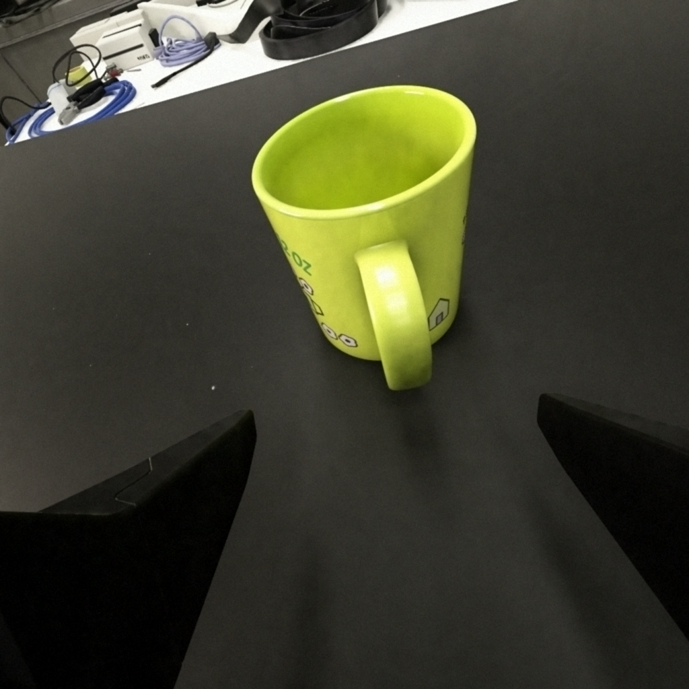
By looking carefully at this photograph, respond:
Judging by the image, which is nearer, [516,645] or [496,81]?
[516,645]

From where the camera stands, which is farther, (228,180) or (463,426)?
(228,180)

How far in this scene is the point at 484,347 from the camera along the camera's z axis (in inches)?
7.13

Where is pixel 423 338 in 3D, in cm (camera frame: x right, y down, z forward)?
(2.5, -0.2, 11.2)

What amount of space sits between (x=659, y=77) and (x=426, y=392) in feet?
1.082

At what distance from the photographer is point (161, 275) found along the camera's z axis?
0.275m

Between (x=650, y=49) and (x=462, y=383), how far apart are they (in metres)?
0.365

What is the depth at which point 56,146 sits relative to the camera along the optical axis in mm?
496

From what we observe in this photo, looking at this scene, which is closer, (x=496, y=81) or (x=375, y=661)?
(x=375, y=661)

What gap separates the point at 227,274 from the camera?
0.846 feet

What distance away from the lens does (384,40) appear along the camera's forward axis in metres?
0.449

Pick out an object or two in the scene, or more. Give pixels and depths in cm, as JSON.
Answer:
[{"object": "pliers", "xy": [71, 107], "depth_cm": 63.6}, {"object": "yellow green mug", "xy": [404, 153], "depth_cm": 17.0}, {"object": "purple cable coil", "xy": [194, 50], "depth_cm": 68.0}]

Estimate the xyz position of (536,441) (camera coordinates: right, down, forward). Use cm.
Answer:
(8.3, 4.2, 15.1)

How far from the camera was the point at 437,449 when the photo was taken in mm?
158

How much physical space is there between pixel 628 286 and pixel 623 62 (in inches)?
10.17

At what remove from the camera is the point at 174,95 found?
582mm

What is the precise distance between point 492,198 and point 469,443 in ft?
0.569

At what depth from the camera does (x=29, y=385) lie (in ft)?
0.782
